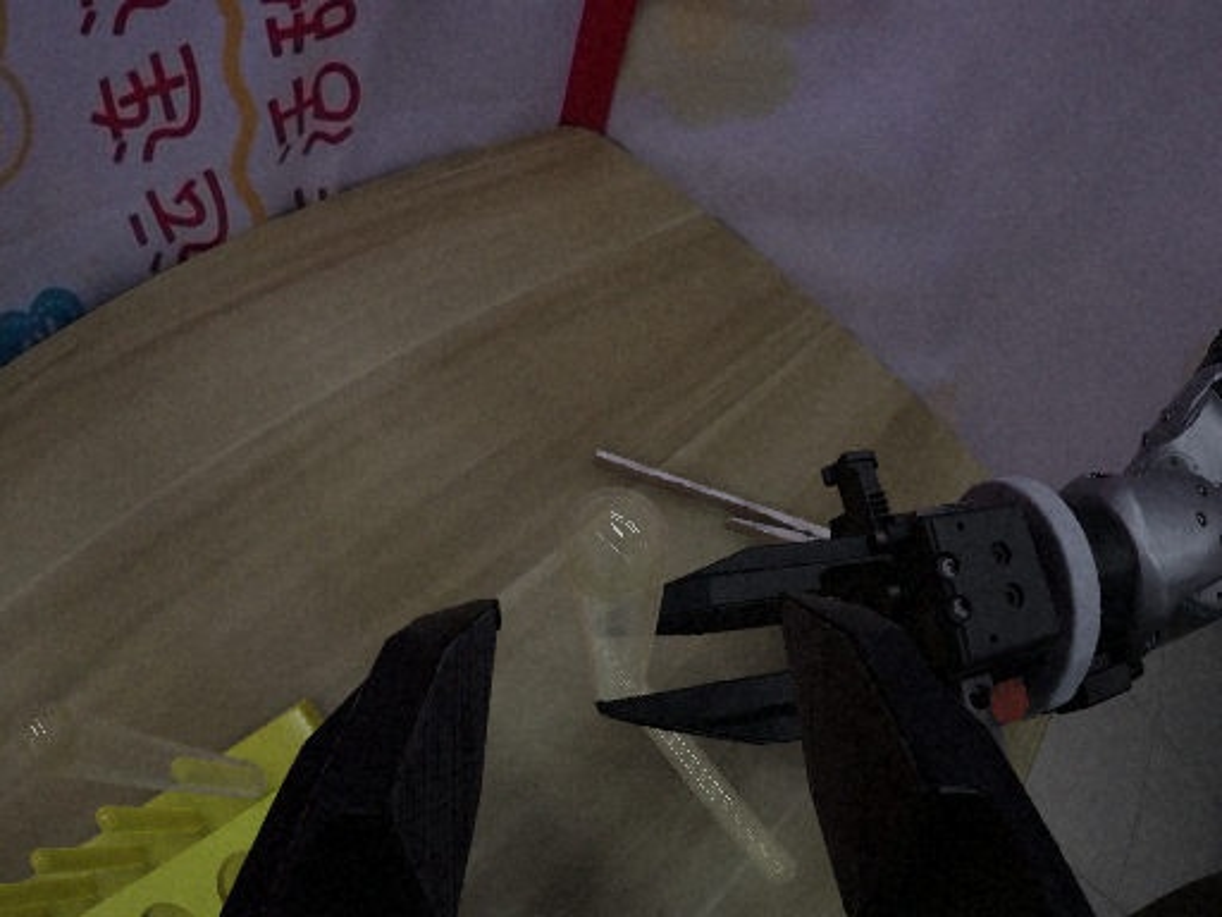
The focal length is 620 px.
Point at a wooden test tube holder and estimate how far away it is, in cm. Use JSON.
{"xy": [769, 528], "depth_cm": 31.6}
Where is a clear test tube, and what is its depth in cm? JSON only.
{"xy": [626, 569], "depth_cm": 6.7}
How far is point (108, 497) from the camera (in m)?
0.24
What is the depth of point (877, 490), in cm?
16.8
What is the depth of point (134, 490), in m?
0.24
